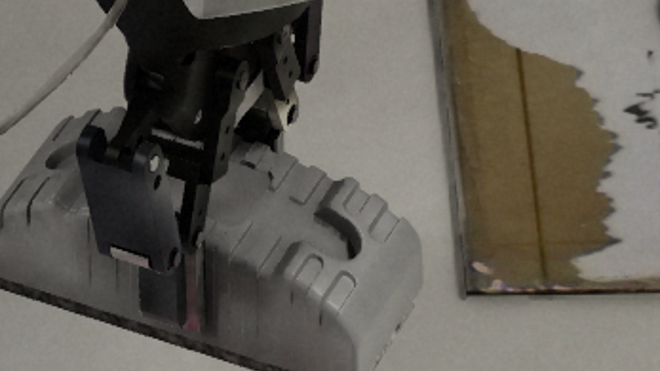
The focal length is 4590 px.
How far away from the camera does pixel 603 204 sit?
1.726 m

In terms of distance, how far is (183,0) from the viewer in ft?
4.513

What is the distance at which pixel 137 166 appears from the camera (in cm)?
143.8

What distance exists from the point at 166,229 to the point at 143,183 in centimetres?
3.0

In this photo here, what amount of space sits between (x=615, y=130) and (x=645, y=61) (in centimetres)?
4.2

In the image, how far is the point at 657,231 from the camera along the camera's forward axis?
1.716 metres

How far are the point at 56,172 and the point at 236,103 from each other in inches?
3.66

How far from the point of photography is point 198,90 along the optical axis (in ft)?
4.807

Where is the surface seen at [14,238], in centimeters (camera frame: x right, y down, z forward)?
(-10.6, 1.8, 154.6)

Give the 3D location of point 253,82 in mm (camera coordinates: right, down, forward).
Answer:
(-25, -34, 1504)

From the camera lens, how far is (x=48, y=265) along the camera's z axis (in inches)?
60.88

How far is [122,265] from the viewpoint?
5.026ft

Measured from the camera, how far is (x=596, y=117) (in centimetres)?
176.3

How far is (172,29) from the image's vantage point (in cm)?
143.9

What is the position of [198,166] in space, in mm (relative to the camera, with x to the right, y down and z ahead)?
(-42, -6, 1482)

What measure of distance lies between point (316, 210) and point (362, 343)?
0.050 meters
